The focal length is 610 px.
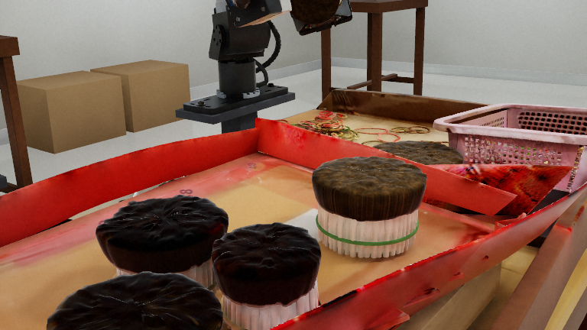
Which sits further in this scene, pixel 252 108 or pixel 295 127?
pixel 252 108

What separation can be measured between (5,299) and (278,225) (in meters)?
0.16

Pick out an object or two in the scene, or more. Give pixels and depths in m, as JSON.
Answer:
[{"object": "red tray", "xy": [358, 315], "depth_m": 0.261}, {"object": "pink plastic basket", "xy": [498, 137], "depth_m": 0.587}]

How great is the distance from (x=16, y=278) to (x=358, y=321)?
8.44 inches

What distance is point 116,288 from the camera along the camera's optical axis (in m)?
0.27

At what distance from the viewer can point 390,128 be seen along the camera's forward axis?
84.7 cm

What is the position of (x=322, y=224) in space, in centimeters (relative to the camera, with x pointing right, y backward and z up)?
(1.9, -39.6, -3.8)

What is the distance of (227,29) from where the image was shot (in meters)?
0.94

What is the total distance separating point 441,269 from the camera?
29.3 cm

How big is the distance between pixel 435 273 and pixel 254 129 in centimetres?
28.6

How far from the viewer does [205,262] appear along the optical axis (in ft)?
1.05

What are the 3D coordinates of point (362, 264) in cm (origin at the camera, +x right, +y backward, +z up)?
(4.3, -38.0, -6.2)

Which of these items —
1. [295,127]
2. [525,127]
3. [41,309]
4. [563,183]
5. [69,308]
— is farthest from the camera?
[525,127]

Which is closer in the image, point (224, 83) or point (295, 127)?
point (295, 127)

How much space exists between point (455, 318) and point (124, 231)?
198 millimetres

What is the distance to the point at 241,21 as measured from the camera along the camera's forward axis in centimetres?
43.8

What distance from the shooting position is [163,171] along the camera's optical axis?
1.601ft

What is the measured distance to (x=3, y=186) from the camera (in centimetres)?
68.2
